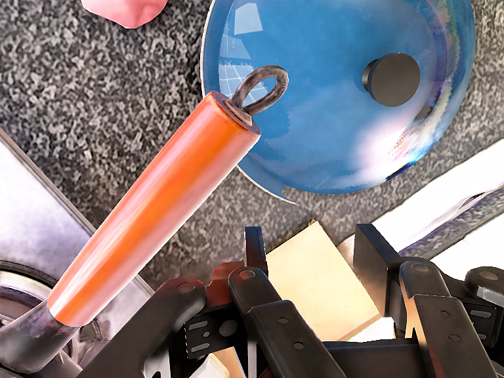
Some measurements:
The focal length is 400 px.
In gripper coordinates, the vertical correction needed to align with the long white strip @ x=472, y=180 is 0.061 m down.
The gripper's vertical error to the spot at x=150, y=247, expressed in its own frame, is 0.013 m down.
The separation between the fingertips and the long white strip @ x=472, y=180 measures 0.385 m.
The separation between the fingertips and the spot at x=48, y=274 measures 0.304 m.
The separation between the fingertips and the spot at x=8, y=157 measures 0.289 m.
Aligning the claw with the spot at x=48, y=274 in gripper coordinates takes 0.210 m left and 0.118 m down.
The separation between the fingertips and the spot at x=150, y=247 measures 0.080 m.
